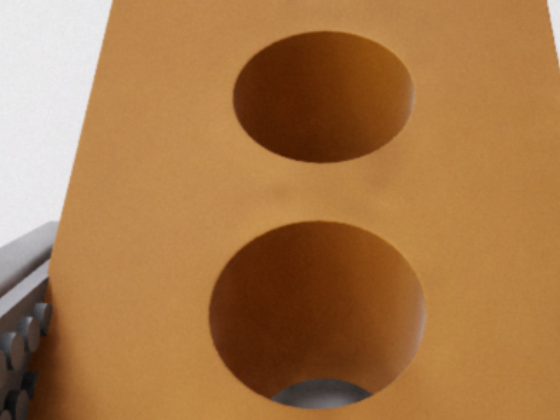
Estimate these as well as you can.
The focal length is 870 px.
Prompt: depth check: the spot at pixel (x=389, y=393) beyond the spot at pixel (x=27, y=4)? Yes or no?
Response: No.

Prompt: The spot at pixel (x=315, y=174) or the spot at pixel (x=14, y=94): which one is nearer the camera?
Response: The spot at pixel (x=315, y=174).

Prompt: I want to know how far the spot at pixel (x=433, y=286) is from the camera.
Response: Approx. 0.081 meters.

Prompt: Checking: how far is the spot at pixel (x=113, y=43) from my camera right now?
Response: Approx. 0.103 meters.

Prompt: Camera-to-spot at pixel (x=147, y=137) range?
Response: Approx. 0.094 meters.

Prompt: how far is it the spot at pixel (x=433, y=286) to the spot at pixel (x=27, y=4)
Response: Approx. 0.128 meters.

